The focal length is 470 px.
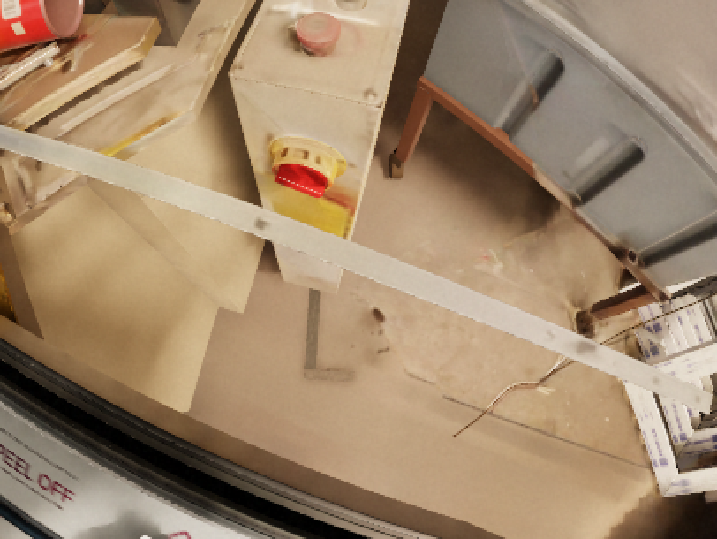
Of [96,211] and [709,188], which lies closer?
[96,211]

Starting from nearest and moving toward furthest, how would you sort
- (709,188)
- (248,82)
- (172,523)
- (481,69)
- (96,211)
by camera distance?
(172,523)
(248,82)
(96,211)
(709,188)
(481,69)

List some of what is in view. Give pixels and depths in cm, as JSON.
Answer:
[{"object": "long dark profile", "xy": [50, 394], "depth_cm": 19.3}, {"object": "brown stand", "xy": [421, 106], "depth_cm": 92.9}, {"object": "long steel strip", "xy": [327, 242], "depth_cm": 24.3}, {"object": "grey try square", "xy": [311, 366], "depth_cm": 112.5}]

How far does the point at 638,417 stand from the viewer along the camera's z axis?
1149 mm

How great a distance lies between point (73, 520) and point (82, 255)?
0.338 meters

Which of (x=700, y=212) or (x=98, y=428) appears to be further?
(x=700, y=212)

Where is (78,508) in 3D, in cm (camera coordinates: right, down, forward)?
(-13.7, 11.8, 17.9)

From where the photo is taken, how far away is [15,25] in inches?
9.18

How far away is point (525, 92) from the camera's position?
733 millimetres

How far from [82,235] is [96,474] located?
32.7 cm

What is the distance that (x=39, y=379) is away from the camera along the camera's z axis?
164 mm

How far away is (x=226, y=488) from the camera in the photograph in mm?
192

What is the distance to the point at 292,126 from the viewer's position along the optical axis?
1.332 feet

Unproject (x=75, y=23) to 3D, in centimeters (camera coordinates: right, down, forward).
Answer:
(-21.5, -19.5, 27.9)

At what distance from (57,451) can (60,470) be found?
0.40 inches

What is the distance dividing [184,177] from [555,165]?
2.115 ft

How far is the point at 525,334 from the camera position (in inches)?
9.76

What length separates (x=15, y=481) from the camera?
0.177 m
